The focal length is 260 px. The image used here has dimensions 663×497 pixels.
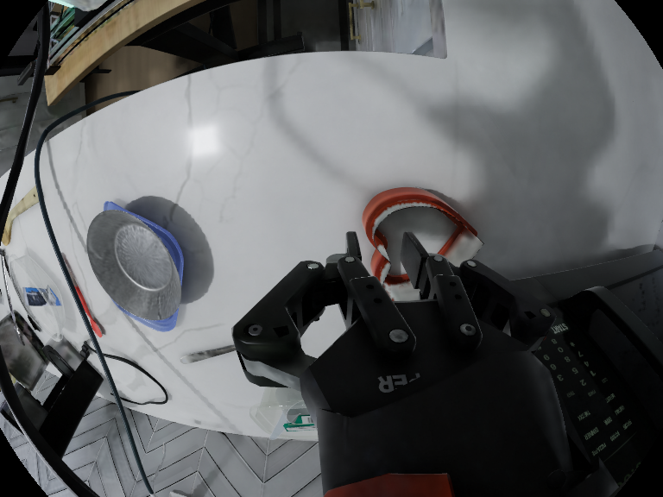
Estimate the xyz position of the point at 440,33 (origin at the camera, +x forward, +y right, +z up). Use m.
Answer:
(0.160, 0.097, 0.191)

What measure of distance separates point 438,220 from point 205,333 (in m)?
0.307

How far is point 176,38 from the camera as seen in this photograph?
38.8cm

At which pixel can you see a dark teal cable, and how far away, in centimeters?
[85,107], 22.5 centimeters

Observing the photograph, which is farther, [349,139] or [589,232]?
[589,232]

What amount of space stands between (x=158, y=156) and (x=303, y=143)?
5.58 inches

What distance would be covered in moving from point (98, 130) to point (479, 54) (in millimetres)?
385

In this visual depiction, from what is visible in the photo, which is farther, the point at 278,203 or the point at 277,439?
the point at 277,439

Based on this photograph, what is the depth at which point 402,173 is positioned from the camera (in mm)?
214

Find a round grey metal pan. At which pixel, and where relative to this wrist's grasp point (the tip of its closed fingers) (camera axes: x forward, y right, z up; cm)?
(126, 279), offset (6.7, -27.6, -3.9)

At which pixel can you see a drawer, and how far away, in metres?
(360, 35), 0.623 metres

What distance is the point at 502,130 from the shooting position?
191mm

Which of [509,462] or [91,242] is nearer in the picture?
[509,462]

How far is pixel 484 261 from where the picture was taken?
0.838 ft

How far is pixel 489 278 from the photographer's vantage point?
110mm

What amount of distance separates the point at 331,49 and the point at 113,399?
1.430m

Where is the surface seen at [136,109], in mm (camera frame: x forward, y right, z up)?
(174, -187, 134)

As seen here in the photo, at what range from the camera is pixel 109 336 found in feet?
1.038

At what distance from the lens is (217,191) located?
21.7cm

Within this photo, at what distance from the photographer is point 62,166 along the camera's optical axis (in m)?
0.187
